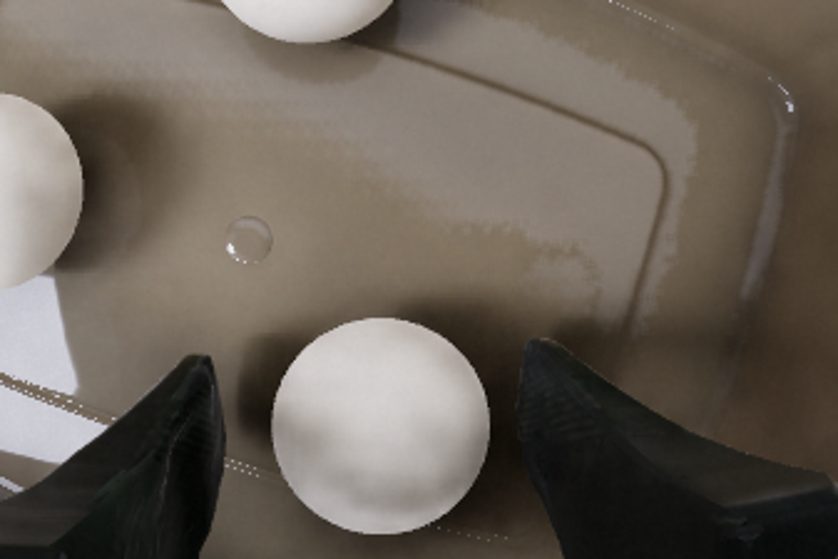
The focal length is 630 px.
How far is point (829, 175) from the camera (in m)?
0.12
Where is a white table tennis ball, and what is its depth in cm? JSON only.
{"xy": [414, 421], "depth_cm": 9.7}
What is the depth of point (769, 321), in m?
0.13
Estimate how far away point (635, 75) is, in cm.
13.3
